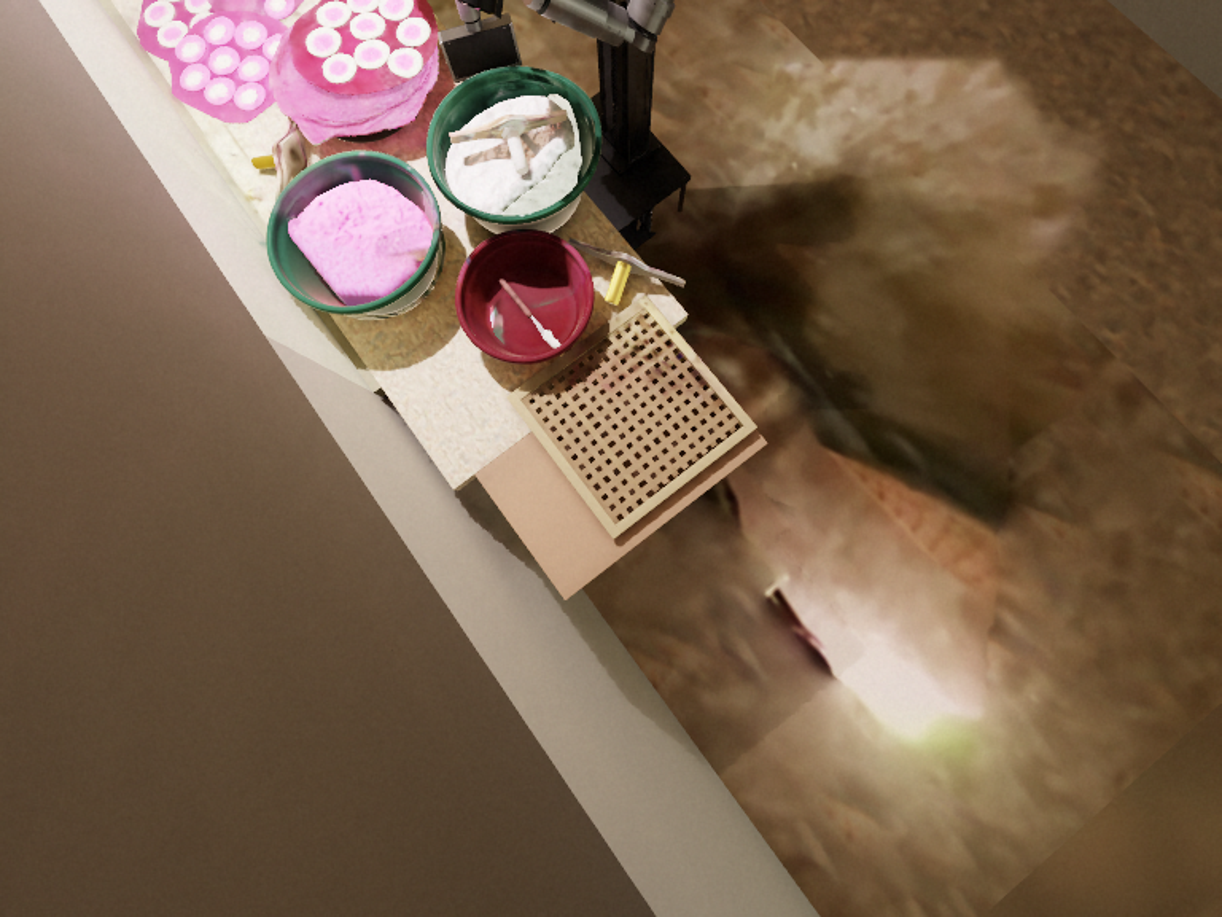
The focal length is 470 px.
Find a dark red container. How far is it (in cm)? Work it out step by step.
Location: (484, 308)
Opposite edges: (455, 296), (594, 296)
Size in pixels = 594 - 455 = 139 px
True size ≈ 30.6 cm
Distance from the camera = focal length * true size / size in pixels = 470 * 30.6 / 139 = 103.5 cm
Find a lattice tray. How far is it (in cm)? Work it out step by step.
Location: (629, 319)
Opposite edges: (560, 467), (700, 359)
Size in pixels = sqrt((700 - 560)^2 + (467 - 359)^2) = 177 px
True size ≈ 39.8 cm
Distance from the camera = focal length * true size / size in pixels = 470 * 39.8 / 177 = 105.7 cm
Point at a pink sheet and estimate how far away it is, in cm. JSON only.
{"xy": [319, 110], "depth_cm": 111.7}
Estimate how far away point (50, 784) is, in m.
0.214
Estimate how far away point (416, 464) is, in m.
1.016
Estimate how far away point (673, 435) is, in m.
1.034
